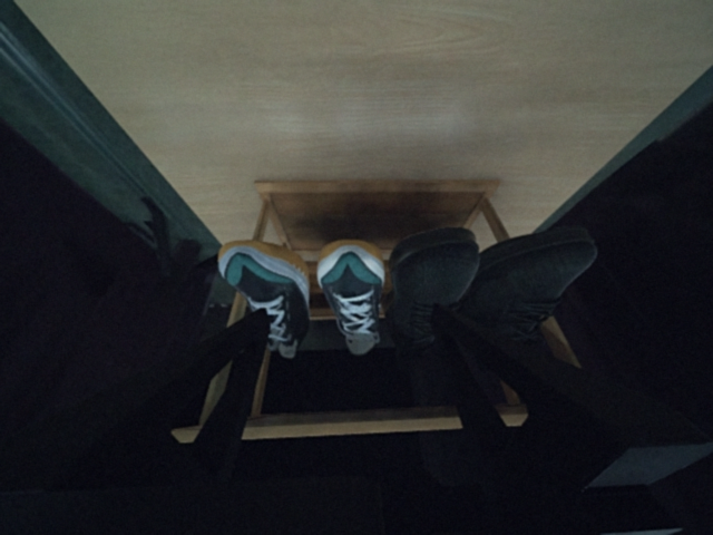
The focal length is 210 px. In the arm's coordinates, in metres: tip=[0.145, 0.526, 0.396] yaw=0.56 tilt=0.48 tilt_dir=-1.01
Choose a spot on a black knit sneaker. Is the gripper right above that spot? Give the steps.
Black knit sneaker: at (422, 275)
Spot straight below the gripper: (345, 88)
Offset right in the image ~ 0.075 m
Offset up in the image ~ -0.074 m
Image right, in the arm's axes = (cos(yaw), sin(yaw)) = (cos(0.56), sin(0.56)) = (0.847, 0.531)
Image up, in the arm's axes = (-sin(yaw), cos(yaw)) = (-0.531, 0.847)
Move = offset right * image right + offset up * image up = 0.075 * (0.847, 0.531) + (-0.074) * (-0.531, 0.847) = (0.103, -0.023) m
Target = tip + move = (0.145, 0.526) + (0.103, -0.023) = (0.248, 0.503) m
Length of the move = sqrt(0.103**2 + (-0.023)**2) = 0.106 m
Lined up (within 0.02 m)? 0.106 >= 0.02, so no
